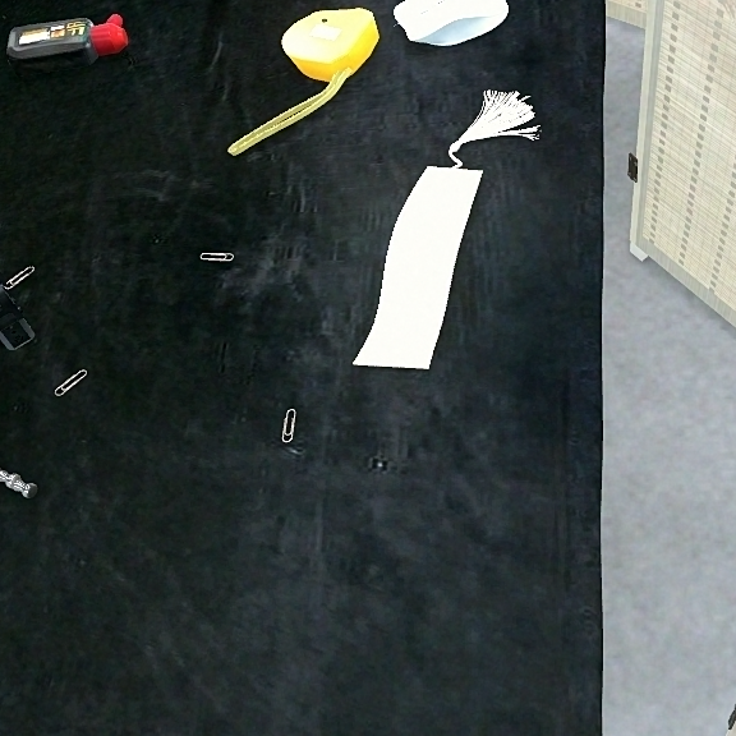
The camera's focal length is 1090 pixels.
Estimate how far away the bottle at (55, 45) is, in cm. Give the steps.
True size: about 7.9 cm
Opposite edges: (6, 53), (91, 41)
Apparent size = sqrt((91 - 6)^2 + (53 - 41)^2) = 86 px
Depth = focal length * true size / apparent size = 1090 * 7.9 / 86 = 100.1 cm
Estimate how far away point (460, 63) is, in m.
1.030
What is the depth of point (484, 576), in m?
0.734
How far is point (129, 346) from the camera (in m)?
0.861
